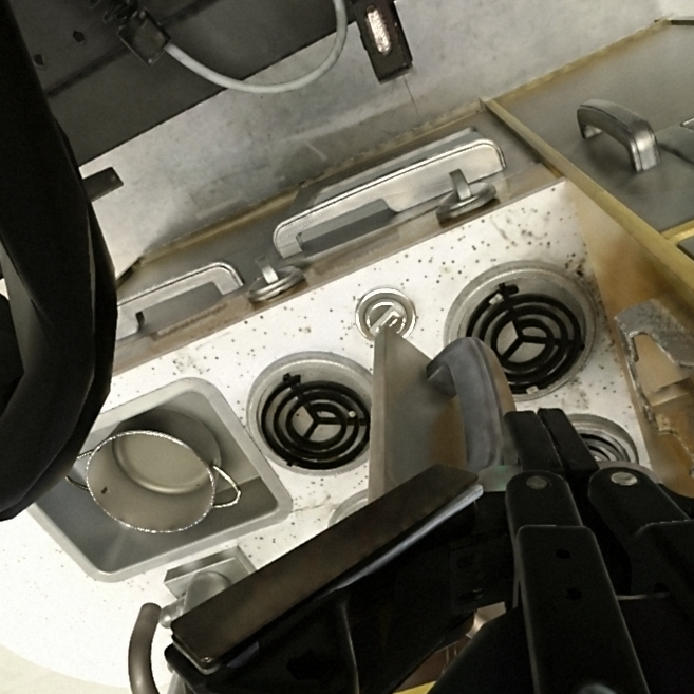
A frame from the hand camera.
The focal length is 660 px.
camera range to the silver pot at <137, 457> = 74.1cm
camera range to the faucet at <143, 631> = 55.3cm
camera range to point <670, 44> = 80.7cm
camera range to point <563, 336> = 56.3cm
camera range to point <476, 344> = 28.0cm
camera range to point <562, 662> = 7.1cm
